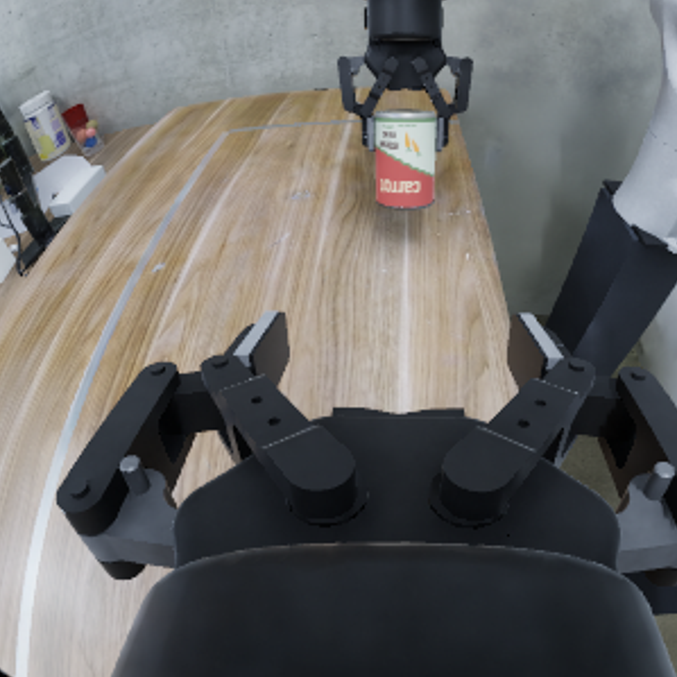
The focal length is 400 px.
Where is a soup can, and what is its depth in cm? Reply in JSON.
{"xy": [397, 155], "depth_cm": 38.5}
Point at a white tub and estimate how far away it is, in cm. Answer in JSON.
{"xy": [35, 112], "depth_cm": 75.9}
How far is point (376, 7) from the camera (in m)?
0.31
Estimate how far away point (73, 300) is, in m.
0.45
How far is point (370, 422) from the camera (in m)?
0.09
